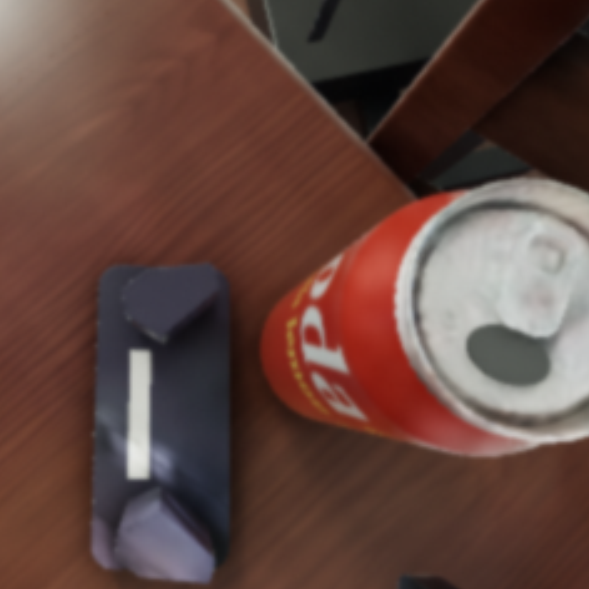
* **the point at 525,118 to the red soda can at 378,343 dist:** 7.1 in
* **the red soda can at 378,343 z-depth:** 4.1 in
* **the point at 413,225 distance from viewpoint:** 4.3 in
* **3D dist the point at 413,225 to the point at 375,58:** 36.9 in
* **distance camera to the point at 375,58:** 37.3 in
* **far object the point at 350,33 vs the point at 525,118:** the point at 350,33
